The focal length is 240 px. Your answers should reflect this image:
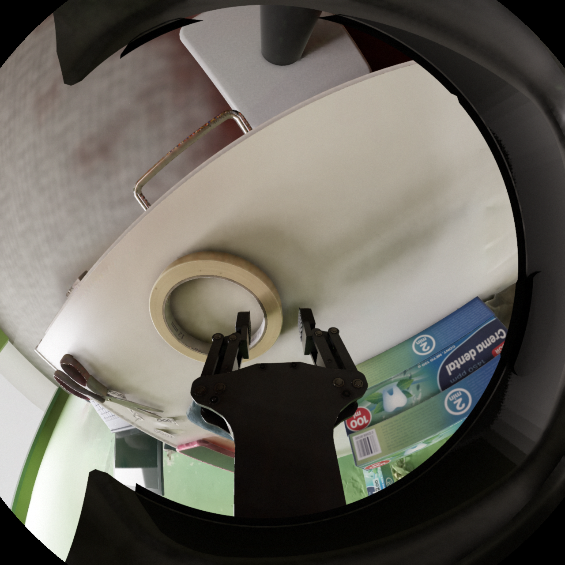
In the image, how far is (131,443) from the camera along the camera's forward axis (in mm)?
582

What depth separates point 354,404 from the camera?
0.408 ft

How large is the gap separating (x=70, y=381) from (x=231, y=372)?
0.294 metres

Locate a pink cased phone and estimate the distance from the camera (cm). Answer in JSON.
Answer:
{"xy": [216, 459], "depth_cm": 35.3}

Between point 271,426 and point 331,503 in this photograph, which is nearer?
point 331,503

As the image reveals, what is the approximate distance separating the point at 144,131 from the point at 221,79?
49.4 cm

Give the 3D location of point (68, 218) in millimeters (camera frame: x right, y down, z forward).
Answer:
(-1185, -353, 952)

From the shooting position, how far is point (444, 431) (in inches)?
5.62

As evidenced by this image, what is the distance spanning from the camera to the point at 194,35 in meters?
0.447

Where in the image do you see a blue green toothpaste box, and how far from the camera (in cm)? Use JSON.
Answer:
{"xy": [450, 329], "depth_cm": 20.1}

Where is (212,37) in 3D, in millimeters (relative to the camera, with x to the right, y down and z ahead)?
(-218, -761, 460)

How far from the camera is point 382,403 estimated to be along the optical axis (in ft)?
0.634

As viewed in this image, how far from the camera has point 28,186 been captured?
0.793m

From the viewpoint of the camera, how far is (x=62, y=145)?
0.740m

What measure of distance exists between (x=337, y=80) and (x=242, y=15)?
0.387m

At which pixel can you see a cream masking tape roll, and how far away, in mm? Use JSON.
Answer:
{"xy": [261, 289], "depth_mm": 166}

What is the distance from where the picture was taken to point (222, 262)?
0.501 feet

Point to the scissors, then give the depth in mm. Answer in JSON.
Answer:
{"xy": [80, 386], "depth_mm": 229}

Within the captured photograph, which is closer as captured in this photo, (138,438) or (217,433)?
(217,433)

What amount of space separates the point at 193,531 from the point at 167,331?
0.636 ft

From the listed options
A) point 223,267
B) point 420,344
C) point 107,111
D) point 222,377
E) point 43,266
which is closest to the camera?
point 222,377
